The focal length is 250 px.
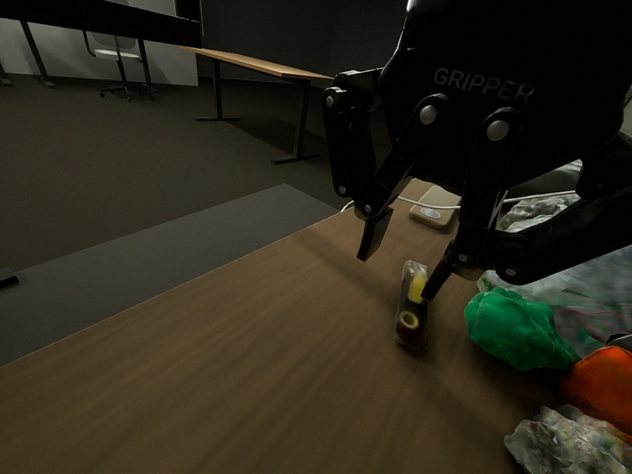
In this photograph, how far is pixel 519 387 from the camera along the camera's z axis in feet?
0.621

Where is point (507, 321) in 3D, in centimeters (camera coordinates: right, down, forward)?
(14.5, 6.4, 19.0)

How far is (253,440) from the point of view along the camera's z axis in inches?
5.43

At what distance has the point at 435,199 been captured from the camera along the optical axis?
43.9 centimetres

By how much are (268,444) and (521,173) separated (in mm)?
177

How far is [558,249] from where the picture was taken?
9.4 cm

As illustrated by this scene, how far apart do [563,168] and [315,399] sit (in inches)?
24.41

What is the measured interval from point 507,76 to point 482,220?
5.0cm

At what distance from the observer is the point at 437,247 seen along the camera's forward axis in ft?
1.093

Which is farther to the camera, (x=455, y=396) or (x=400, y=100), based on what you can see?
(x=455, y=396)

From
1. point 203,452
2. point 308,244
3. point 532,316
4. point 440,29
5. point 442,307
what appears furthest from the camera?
point 308,244

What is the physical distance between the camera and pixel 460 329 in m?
0.225

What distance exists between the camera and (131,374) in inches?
6.07

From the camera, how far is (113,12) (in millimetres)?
257

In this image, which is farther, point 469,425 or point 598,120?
point 469,425

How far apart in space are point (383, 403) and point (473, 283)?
0.187m

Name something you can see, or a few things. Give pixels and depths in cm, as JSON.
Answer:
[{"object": "rectangular bar", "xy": [415, 326], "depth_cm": 20.0}]

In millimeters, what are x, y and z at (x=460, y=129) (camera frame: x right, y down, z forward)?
(57, -42, 99)
